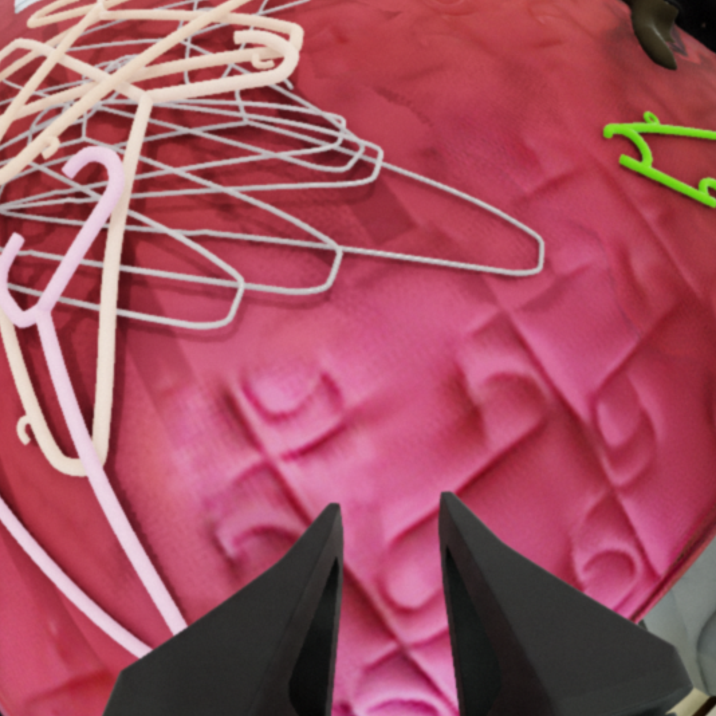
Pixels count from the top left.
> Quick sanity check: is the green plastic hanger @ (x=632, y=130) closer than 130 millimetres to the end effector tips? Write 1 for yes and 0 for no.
0
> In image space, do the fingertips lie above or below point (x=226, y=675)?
Above
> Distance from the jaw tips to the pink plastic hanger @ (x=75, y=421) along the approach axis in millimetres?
48 millimetres
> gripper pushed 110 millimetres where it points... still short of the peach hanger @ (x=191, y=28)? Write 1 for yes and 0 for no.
1
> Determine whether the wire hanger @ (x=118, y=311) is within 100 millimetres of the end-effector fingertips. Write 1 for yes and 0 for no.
0
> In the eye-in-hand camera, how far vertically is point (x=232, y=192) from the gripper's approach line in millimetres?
Up: 86 millimetres
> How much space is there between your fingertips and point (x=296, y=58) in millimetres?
240 millimetres
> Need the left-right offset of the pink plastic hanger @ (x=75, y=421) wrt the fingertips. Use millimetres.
Left: 144 millimetres
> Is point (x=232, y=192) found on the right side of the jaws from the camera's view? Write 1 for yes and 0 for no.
0
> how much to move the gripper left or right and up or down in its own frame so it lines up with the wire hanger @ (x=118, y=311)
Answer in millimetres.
Left: 134 millimetres, up: 34 millimetres
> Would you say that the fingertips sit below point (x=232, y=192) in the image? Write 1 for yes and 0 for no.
1
